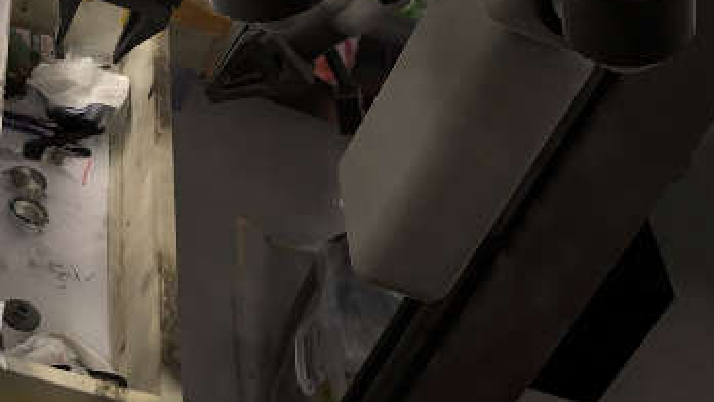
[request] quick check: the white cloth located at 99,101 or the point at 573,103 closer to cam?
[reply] The point at 573,103
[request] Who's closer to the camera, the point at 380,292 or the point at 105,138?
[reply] The point at 105,138
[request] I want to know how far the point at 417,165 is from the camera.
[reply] Approx. 5.0 feet
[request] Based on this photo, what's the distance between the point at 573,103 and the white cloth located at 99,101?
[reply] Approx. 1.8 feet
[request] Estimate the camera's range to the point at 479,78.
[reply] Approx. 4.8 feet
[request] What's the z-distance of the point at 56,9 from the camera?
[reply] Approx. 6.3 feet
